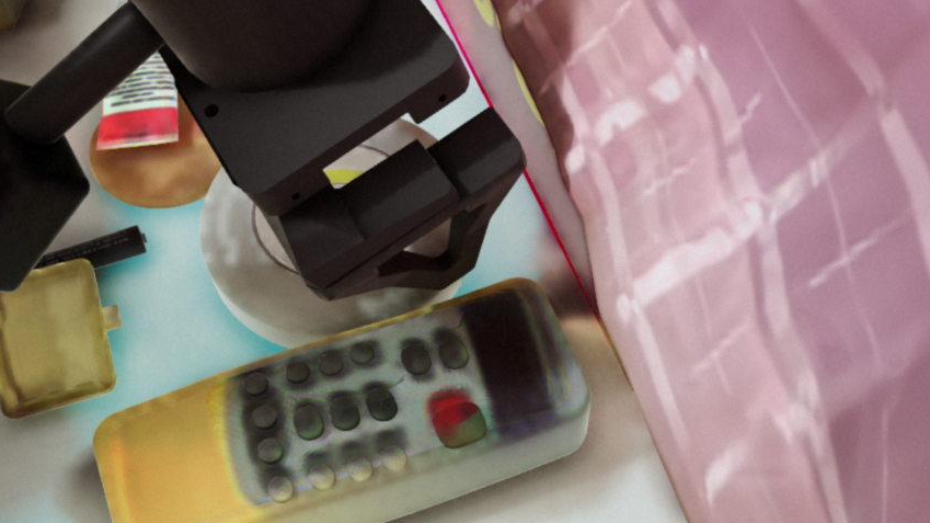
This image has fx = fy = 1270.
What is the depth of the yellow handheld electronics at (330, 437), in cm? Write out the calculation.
Physical size ≈ 14.0 cm
Opposite edges: (110, 515), (573, 351)
Size in pixels = √((573 − 110)² + (515 − 351)²) = 491 px
Depth = focal length × physical size / size in pixels = 1270 × 14.0 / 491 = 36.2 cm
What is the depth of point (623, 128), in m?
0.34
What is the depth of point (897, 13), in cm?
24.5
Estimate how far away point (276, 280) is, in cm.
41.0
